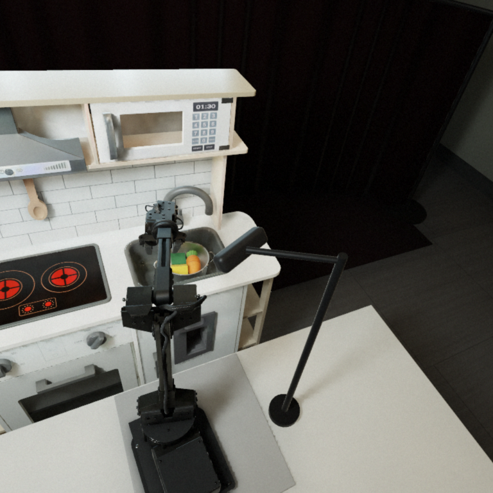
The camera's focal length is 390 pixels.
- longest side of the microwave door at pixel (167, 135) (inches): 10.6
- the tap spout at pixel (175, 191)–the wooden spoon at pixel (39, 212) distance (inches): 11.8
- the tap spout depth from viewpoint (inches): 37.9
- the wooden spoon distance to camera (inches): 34.2
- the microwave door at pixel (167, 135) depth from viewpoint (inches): 31.8
